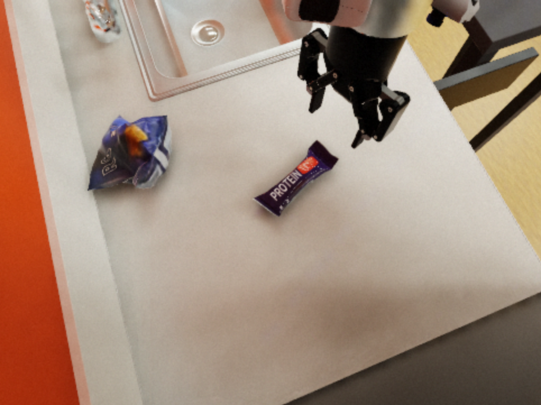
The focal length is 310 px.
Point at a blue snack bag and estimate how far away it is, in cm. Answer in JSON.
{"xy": [144, 147], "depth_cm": 44.6}
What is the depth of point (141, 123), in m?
0.45
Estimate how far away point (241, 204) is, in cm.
49.2
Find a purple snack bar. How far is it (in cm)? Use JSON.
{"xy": [287, 185], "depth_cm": 47.2}
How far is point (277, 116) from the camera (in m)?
0.54
